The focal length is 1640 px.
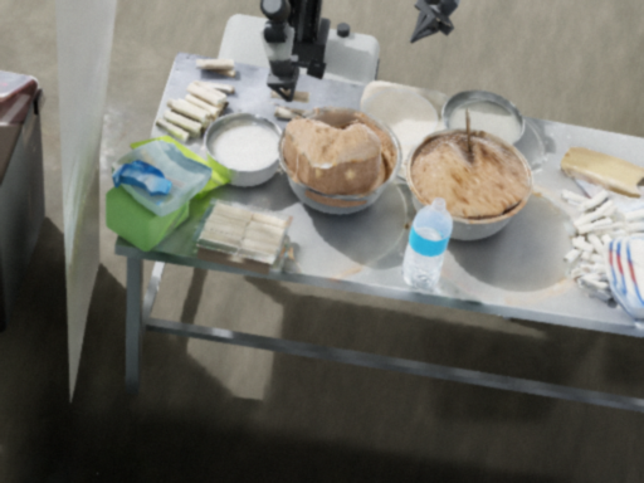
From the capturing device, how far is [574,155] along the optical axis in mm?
4144

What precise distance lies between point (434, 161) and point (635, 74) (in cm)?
166.6

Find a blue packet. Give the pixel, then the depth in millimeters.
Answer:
(159, 186), 3727 millimeters

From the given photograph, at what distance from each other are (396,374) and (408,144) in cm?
68.9

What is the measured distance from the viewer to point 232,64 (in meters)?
4.216

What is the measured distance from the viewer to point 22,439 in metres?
4.202

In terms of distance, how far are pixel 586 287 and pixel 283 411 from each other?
0.929 metres

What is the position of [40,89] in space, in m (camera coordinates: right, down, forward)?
(-0.734, -0.396, 4.286)

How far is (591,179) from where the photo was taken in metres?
4.088

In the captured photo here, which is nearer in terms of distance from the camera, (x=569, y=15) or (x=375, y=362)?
(x=375, y=362)

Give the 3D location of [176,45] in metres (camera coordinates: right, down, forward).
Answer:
(-0.461, -0.620, 5.202)

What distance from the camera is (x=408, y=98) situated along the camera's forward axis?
166.42 inches

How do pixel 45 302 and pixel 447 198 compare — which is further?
pixel 45 302

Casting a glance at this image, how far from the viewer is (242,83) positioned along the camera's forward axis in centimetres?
422.0

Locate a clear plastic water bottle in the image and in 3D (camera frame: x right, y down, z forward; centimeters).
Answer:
(429, 234), at (24.1, -1.6, 367.6)

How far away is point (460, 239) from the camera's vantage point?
3946mm

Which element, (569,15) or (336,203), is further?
(569,15)

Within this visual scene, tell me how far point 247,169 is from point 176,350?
2.301 ft

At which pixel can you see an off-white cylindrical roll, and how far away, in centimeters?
(191, 88), 412.6 centimeters

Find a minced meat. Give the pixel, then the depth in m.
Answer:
[341,154], 3.835 m

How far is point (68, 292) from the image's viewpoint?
3957 mm
